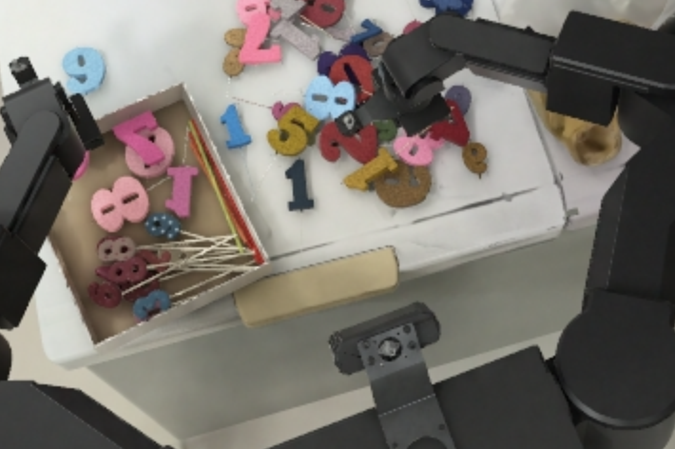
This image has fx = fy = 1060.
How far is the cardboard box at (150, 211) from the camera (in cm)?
137.1
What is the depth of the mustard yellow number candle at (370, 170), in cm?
146.2
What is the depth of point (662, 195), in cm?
108.0
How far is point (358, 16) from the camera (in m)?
1.59
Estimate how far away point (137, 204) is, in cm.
143.5
